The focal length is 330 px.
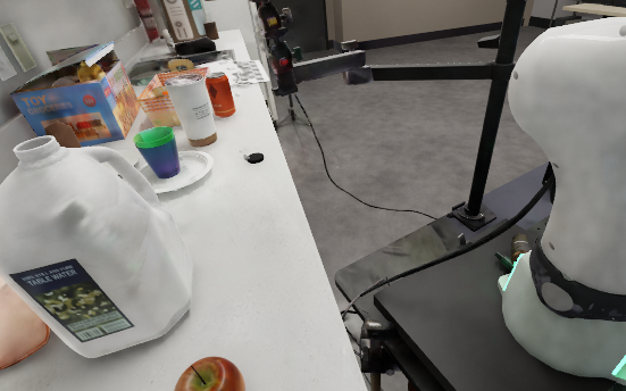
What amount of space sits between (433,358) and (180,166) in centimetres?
62.9

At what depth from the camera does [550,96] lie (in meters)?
0.266

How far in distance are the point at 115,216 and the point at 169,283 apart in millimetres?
113

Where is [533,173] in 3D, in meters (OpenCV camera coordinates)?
(0.575, -0.058, 0.829)

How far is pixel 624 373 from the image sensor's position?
1.254ft

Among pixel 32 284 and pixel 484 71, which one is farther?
pixel 484 71

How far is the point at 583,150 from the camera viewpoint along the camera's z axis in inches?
10.75

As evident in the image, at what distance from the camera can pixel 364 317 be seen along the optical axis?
559 mm

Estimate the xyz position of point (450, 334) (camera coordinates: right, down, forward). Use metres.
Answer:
(0.193, 0.194, 0.456)

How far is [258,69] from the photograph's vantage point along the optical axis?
56.10 inches

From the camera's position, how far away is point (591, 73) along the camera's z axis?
0.803 feet

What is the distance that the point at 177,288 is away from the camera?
0.419 metres

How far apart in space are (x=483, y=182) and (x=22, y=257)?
0.712 metres

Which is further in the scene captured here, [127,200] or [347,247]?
[347,247]

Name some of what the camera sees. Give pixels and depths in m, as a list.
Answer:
- red soda can (226, 101): 0.978 m
- blue cup (170, 167): 0.730 m
- white plastic jug (136, 274): 0.364 m
- green cup (160, 135): 0.747 m
- white tumbler (180, 88): 0.762 m

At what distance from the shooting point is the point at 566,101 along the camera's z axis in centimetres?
26.1

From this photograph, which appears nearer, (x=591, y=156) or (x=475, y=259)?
(x=591, y=156)

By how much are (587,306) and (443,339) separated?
0.177 meters
